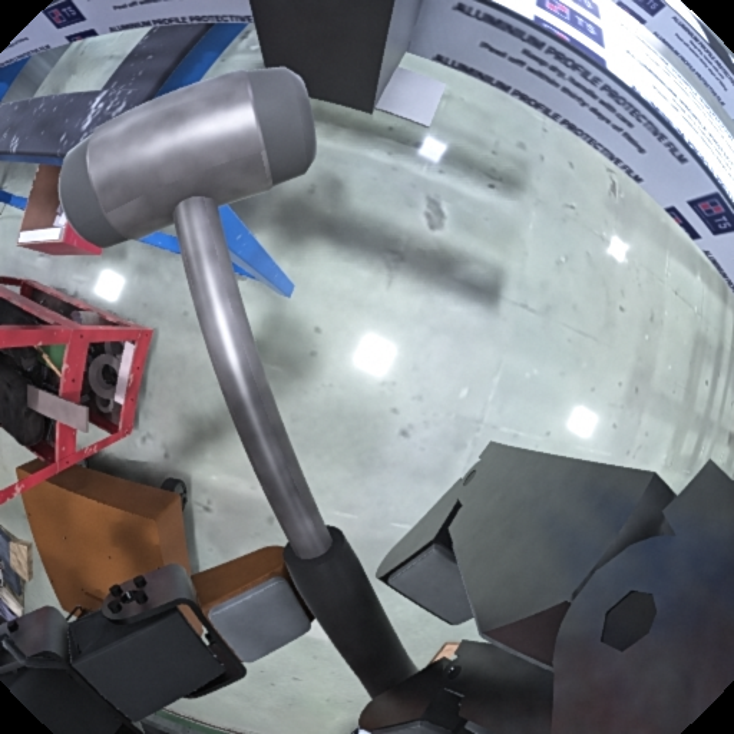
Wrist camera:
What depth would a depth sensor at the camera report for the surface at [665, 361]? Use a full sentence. From the lens, the surface at [665, 361] is about 1.081 m away.
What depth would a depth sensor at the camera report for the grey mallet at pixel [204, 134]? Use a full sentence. From the lens, the grey mallet at pixel [204, 134] is about 0.046 m away.
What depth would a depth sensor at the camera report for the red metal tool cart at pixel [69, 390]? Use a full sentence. From the lens, the red metal tool cart at pixel [69, 390] is about 0.518 m away.
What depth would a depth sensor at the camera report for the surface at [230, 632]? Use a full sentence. From the lens, the surface at [230, 632] is about 0.061 m away.
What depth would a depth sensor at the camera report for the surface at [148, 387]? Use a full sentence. From the lens, the surface at [148, 387] is about 0.904 m away.
